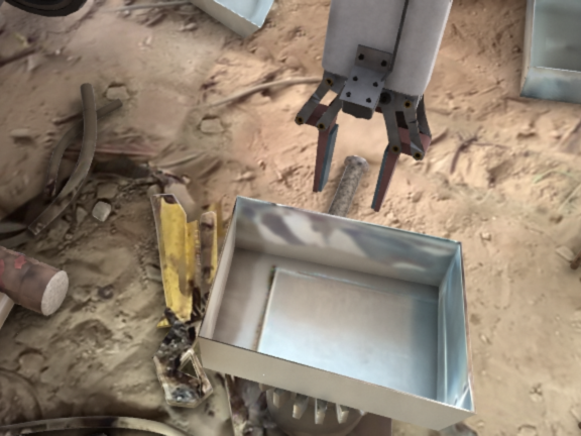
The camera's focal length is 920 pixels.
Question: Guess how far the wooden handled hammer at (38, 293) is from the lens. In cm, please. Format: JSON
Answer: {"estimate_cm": 82.4}

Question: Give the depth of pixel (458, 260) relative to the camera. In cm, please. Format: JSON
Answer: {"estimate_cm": 62.6}

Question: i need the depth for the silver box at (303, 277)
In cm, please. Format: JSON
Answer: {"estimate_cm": 68.6}

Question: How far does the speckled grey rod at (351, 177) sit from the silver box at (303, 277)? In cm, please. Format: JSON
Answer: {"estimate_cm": 24.2}

